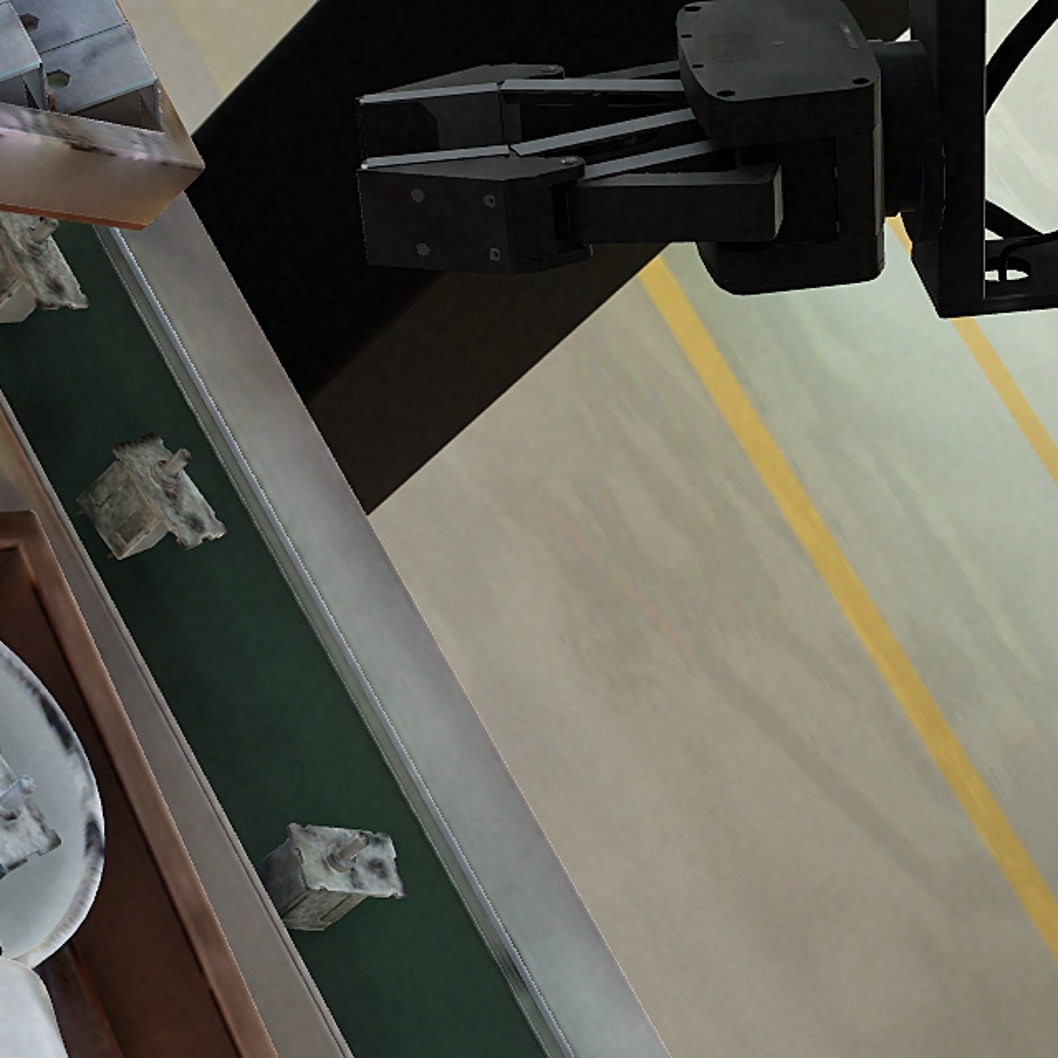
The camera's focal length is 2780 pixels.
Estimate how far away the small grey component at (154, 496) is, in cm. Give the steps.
Real span ≈ 3.5 cm
Edge pixels: (92, 526), (190, 479)
Span in the image = √((190 − 92)² + (526 − 479)²) = 109 px
Depth = focal length × real span ÷ span in the image = 2780 × 3.5 ÷ 109 = 89.3 cm
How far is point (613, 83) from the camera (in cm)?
74.4
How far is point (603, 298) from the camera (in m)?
1.430
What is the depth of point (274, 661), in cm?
95.5
